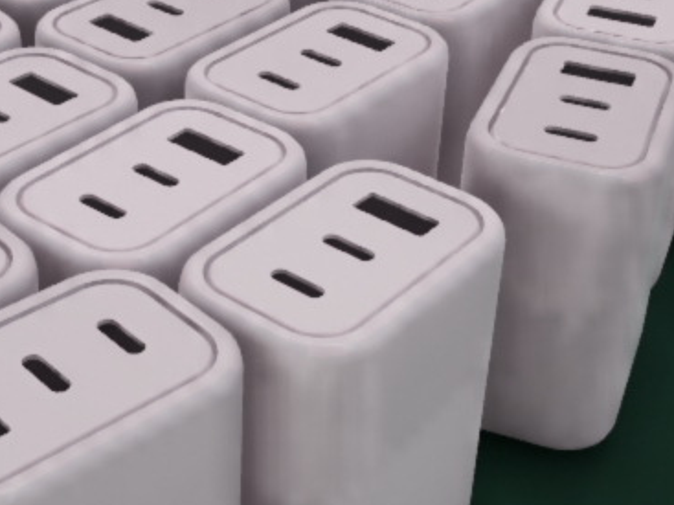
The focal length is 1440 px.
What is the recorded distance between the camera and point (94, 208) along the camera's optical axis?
195 mm

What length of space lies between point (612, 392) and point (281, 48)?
0.076 meters

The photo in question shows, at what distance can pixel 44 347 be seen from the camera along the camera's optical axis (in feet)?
0.552

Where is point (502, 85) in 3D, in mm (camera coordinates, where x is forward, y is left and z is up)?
(228, -26, 26)

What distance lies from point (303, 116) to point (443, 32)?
0.143 ft

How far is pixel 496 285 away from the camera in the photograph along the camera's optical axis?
19.7 centimetres

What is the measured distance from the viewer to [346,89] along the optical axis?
0.739ft

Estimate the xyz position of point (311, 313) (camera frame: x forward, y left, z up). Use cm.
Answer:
(17.7, 0.3, -0.7)

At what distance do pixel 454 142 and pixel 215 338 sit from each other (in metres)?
0.104

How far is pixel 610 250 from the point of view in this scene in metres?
0.213

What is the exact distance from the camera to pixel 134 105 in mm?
220

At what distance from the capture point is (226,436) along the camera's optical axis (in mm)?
169

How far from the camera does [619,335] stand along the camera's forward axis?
8.83 inches

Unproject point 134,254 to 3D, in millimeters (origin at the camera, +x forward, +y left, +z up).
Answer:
(184, 26, 0)

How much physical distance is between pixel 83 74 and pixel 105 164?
1.10 inches

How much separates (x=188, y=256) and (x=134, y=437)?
0.123ft

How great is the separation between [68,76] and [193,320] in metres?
0.067

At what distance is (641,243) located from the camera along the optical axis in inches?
8.49
